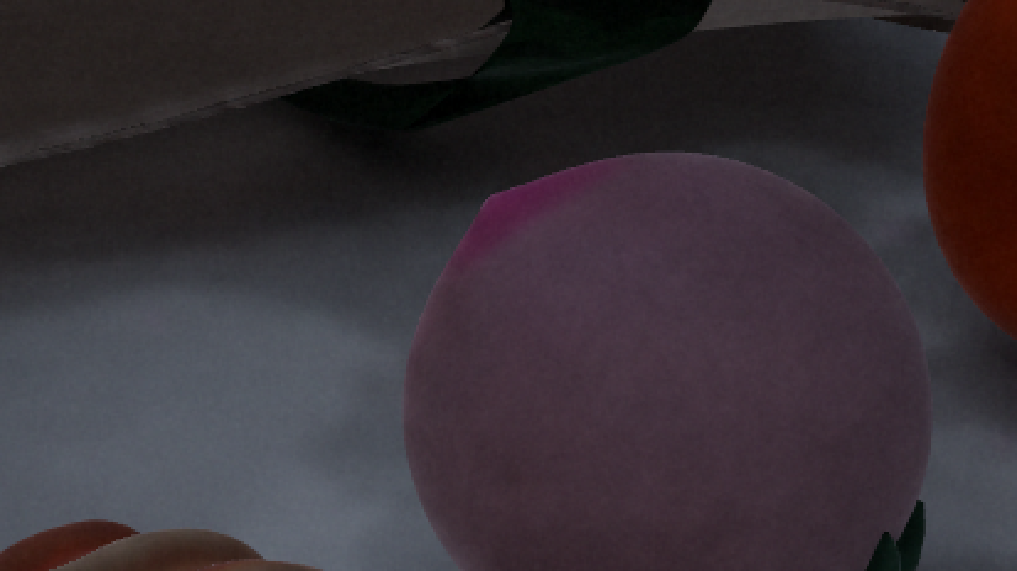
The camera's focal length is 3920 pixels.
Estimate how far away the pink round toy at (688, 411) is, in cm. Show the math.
Physical size ≈ 6.5 cm
Opposite edges: (401, 411), (932, 411)
Size in pixels = 932 - 401 = 531 px
Depth = focal length * physical size / size in pixels = 3920 * 6.5 / 531 = 48.0 cm
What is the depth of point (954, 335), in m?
0.60
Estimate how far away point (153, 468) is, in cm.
55.1
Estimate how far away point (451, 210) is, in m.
0.65
